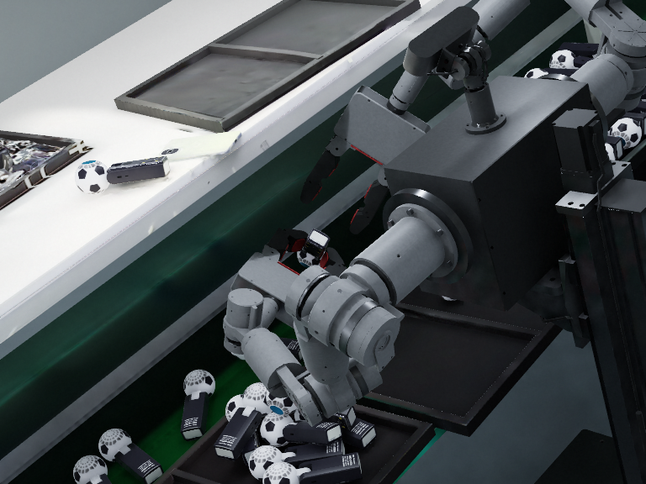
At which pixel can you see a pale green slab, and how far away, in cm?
(179,152), 233.3 cm

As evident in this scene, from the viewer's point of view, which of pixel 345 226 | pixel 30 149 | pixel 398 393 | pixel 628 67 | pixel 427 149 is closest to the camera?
pixel 427 149

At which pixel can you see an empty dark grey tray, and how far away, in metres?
(277,42), 2.703 metres

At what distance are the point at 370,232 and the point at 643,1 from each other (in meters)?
1.293

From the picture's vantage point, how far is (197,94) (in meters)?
2.575

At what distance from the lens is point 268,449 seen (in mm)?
2233

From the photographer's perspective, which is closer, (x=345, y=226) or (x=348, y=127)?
(x=348, y=127)

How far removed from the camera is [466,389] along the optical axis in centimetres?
231.3

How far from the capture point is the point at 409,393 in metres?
2.354

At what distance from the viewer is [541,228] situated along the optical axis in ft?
6.466

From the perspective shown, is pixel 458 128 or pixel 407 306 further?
pixel 407 306

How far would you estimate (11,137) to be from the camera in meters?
2.667

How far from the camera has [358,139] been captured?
2.588 meters

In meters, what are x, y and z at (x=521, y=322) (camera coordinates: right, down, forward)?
(0.393, 0.159, 2.442)

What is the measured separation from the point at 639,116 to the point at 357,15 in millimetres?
643

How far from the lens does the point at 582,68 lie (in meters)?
2.163

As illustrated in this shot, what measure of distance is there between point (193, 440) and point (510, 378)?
646mm

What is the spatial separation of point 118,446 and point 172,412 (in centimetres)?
16.4

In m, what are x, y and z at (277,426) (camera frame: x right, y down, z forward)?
(-0.084, 0.343, 2.295)
